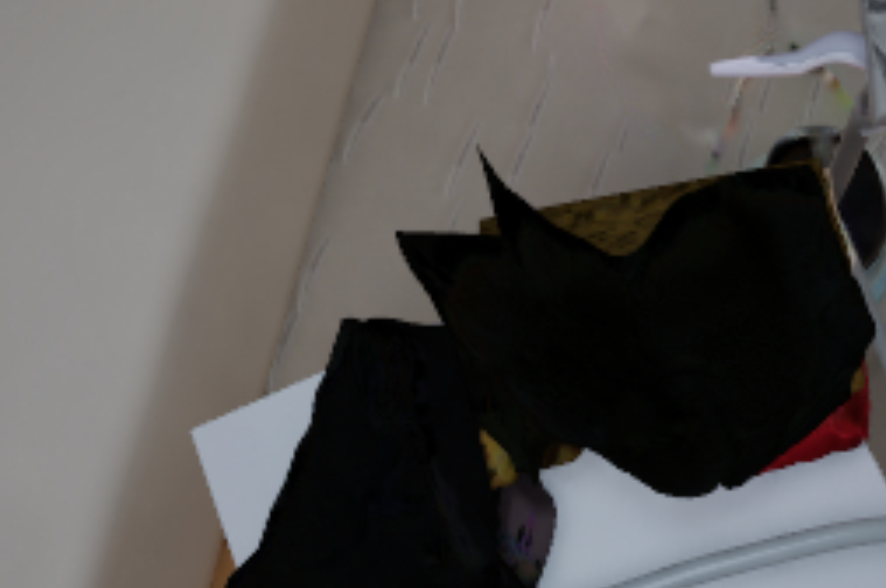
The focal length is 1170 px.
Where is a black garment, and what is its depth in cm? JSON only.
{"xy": [723, 344], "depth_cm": 101.2}
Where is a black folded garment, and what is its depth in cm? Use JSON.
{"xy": [369, 530], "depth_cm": 104.1}
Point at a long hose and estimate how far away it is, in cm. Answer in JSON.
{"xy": [768, 554], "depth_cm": 106.9}
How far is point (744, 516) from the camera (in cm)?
111.7
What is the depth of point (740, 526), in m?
1.115
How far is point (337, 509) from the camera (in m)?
1.060
